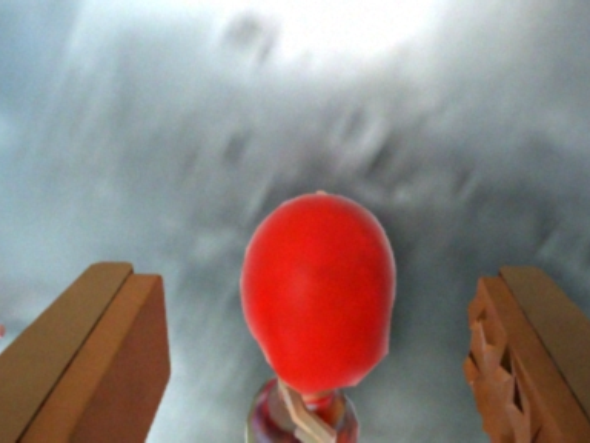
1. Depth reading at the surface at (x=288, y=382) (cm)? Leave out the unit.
6.3
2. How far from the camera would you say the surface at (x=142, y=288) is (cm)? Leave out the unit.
6.0
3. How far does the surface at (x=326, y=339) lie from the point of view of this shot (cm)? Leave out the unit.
6.1
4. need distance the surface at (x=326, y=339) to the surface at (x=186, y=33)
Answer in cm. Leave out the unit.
3.8
